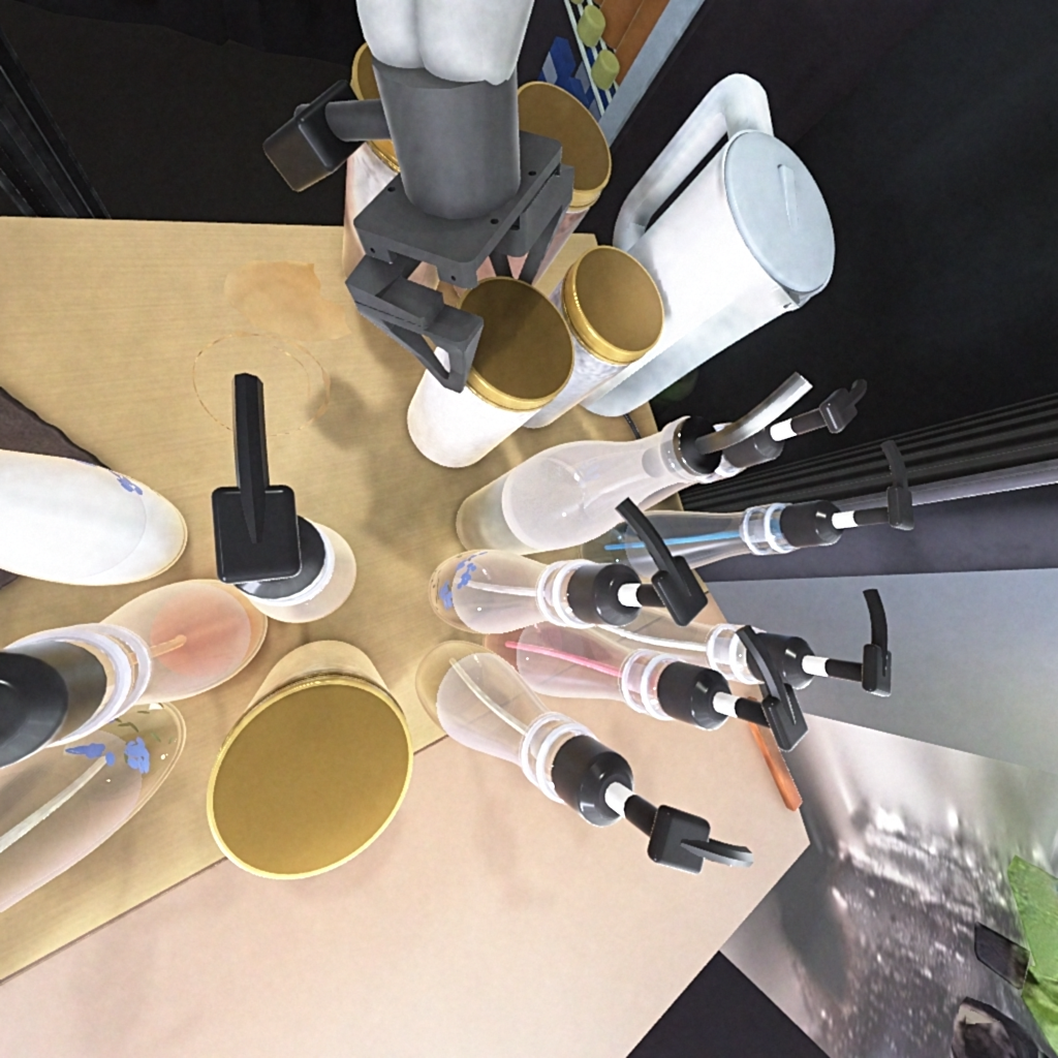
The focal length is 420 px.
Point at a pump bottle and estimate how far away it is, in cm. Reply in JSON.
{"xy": [219, 630], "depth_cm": 22.2}
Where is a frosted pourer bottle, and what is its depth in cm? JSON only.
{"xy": [578, 488], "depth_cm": 24.1}
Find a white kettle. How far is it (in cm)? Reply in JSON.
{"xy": [773, 230], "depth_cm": 30.1}
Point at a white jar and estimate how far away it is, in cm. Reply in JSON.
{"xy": [455, 441], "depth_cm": 35.7}
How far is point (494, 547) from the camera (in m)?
0.362
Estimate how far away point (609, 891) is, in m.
0.447
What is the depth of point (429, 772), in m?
0.384
